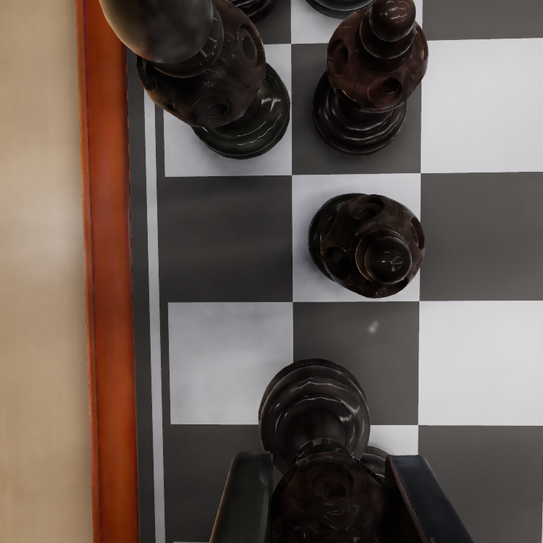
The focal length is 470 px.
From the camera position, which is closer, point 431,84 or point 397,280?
point 397,280

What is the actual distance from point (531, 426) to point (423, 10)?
132 mm

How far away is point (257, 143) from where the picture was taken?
13.1 centimetres

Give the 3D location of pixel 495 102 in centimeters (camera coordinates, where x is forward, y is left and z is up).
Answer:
(13.4, -6.7, 5.1)

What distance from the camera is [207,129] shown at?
13.2 cm

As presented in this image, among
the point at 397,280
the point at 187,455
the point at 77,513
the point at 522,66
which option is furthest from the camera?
the point at 77,513

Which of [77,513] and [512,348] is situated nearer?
[512,348]

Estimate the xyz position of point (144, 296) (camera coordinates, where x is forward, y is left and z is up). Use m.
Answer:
(0.151, 0.040, -0.008)

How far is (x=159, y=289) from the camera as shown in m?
0.150

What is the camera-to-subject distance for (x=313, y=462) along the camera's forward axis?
0.079 meters

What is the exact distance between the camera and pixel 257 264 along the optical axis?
14.6 centimetres

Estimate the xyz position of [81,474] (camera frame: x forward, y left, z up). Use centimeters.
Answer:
(18.2, 7.0, -7.5)

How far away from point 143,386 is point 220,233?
0.055m

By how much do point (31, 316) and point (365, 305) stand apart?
0.397ft

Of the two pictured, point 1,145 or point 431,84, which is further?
point 1,145

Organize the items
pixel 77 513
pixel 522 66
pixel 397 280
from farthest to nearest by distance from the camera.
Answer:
pixel 77 513
pixel 522 66
pixel 397 280

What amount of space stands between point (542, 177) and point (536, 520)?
0.108 meters

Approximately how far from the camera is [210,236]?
147mm

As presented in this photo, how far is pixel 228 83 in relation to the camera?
0.282ft

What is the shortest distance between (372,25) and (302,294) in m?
0.087

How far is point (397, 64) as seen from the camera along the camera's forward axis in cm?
8.5

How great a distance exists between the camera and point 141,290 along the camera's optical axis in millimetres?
151

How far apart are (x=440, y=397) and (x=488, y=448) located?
0.022 m
